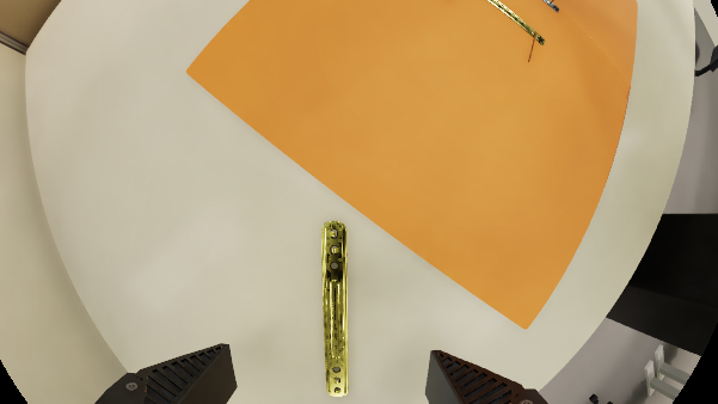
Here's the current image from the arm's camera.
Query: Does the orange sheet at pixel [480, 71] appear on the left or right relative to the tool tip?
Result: Right.
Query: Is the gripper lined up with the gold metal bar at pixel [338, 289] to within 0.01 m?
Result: No.
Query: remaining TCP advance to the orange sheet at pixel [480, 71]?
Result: 4.9 cm.
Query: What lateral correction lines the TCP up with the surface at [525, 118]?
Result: Right: 14.2 cm.
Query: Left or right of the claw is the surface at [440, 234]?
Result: Right.
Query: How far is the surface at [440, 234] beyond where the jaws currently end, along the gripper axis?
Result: 4.9 cm.
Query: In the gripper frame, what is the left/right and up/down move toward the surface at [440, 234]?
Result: Right: 6.9 cm, up: 5.7 cm.
